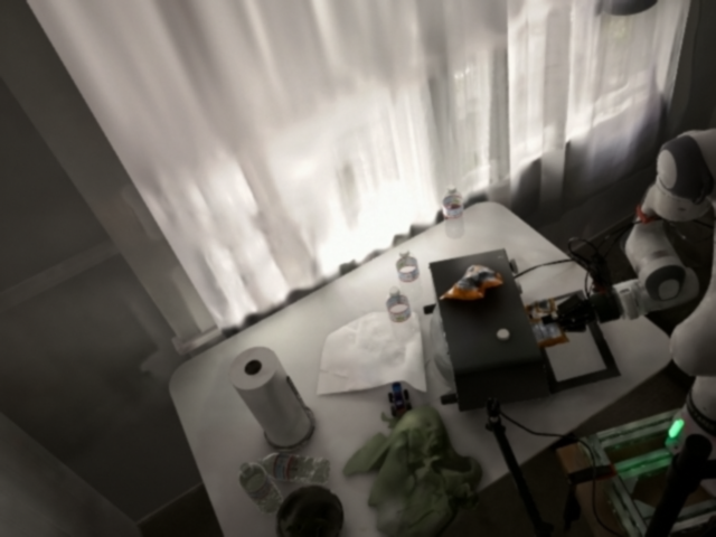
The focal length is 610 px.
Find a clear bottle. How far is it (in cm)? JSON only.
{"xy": [257, 487], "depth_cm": 134.3}
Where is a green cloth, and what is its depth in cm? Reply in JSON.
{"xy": [429, 470], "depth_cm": 140.2}
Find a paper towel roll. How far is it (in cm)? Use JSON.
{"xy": [275, 417], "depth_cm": 144.7}
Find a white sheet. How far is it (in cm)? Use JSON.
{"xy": [368, 364], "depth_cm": 167.1}
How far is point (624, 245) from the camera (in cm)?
144.8
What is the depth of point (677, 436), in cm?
131.0
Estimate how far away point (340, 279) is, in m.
1.928
